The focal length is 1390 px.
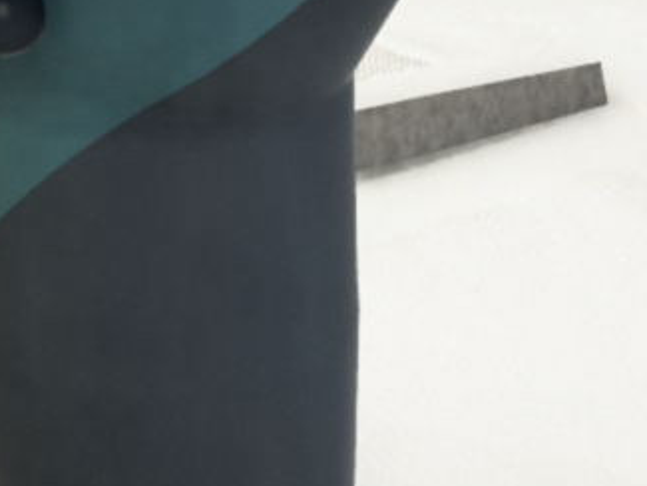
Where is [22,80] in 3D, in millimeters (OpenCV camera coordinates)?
(-24, -13, 113)

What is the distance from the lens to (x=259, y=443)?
132 millimetres

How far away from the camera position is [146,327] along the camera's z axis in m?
0.12

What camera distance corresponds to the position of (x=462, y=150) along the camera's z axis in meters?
0.37

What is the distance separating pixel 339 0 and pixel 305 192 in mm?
19

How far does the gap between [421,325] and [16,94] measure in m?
0.20

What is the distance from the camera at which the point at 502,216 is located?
0.34 m

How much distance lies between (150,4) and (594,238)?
250mm

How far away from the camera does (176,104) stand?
113 mm

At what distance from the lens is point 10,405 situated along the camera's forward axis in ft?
0.43

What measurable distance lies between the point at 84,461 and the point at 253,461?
0.02 meters

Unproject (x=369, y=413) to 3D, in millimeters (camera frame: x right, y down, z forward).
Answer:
(9, 35, 281)

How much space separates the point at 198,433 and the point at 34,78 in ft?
0.12

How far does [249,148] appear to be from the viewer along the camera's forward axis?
118 millimetres

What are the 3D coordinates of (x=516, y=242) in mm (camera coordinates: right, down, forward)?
(47, 0, 336)

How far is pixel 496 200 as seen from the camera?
0.35 m

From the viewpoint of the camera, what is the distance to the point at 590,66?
0.39m
